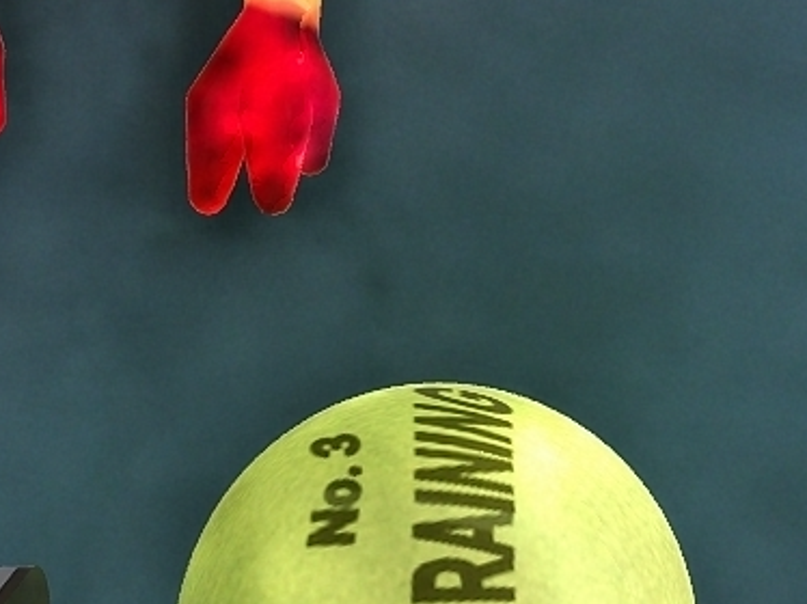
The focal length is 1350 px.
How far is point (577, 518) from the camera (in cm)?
15.2
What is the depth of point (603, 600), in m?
0.15
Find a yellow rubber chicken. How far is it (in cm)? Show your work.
Pixel: (288, 93)
Edge pixels: (198, 75), (334, 75)
Apparent span = 334 − 198 = 136 px
Physical span ≈ 2.0 cm
Depth = focal length × physical span / apparent span = 1350 × 2.0 / 136 = 19.9 cm
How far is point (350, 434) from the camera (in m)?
0.16
